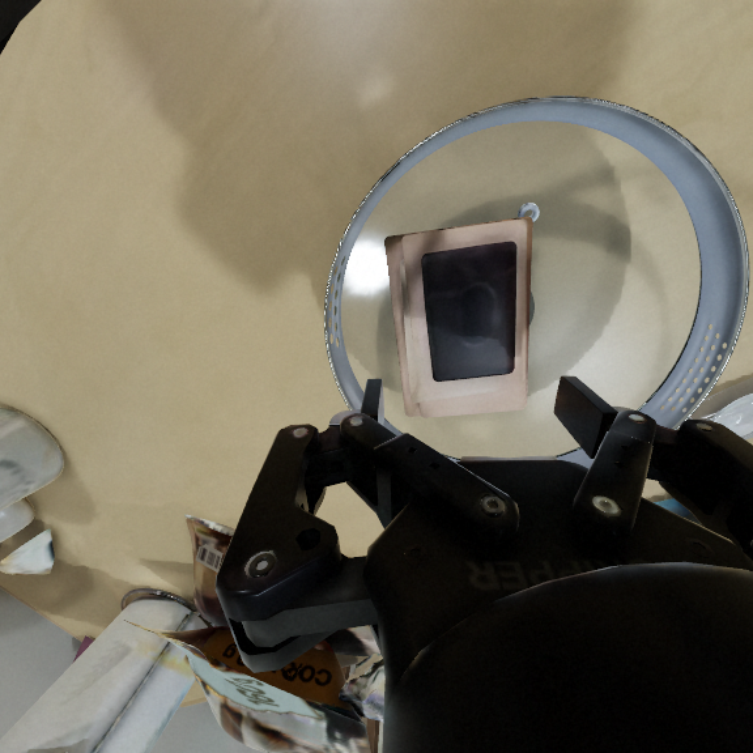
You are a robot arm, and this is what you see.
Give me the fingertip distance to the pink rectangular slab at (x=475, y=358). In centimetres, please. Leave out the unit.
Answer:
2.5
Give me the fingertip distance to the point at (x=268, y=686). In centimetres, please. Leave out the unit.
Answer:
39.2
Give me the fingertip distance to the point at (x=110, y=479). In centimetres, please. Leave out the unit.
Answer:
43.8
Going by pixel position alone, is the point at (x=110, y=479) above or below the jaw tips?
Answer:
below
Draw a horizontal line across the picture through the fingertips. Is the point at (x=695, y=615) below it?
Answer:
yes
